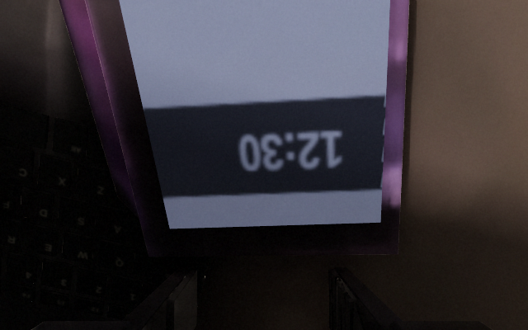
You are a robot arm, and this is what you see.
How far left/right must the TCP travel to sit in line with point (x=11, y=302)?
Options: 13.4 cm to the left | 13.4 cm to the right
13.4 cm to the left
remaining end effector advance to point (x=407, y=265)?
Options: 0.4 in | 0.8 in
0.8 in
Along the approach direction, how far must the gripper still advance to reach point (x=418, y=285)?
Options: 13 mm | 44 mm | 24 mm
24 mm
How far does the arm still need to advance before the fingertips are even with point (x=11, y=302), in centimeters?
1.0 cm.
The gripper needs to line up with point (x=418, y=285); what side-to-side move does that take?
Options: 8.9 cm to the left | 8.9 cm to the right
8.9 cm to the right
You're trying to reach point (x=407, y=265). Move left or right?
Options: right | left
right
